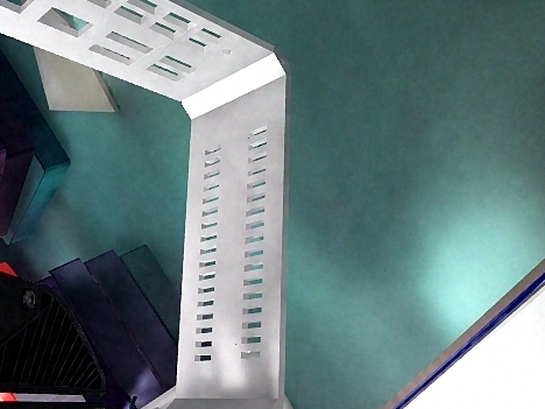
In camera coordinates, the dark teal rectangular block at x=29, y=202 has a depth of 0.53m.
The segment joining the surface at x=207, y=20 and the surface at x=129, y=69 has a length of 0.05m.
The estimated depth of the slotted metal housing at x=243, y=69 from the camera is 0.25m.
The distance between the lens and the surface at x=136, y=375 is 0.43m.
